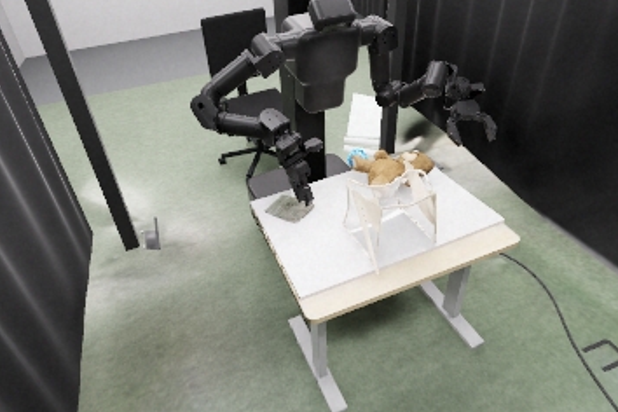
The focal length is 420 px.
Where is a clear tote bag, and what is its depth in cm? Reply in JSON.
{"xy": [379, 208], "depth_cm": 130.8}
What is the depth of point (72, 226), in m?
1.90
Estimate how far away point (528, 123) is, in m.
2.08
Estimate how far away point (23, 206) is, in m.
1.41
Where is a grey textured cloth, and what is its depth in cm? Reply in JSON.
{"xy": [288, 205], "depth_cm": 166.1}
